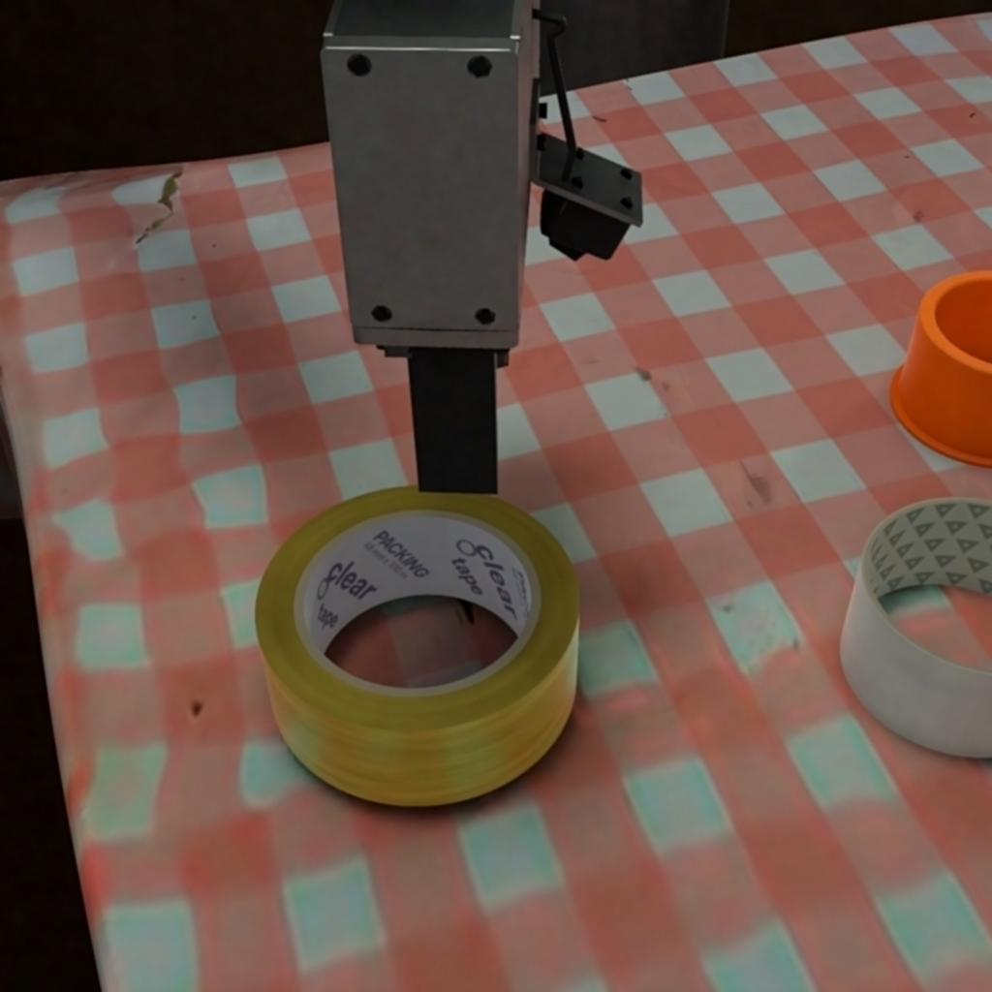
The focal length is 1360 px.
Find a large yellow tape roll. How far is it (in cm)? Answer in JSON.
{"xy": [313, 718], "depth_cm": 43.1}
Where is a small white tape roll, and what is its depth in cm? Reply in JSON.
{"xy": [942, 538], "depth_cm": 49.5}
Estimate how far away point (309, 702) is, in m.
0.427
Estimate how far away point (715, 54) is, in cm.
104.1
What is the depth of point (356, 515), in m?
0.485
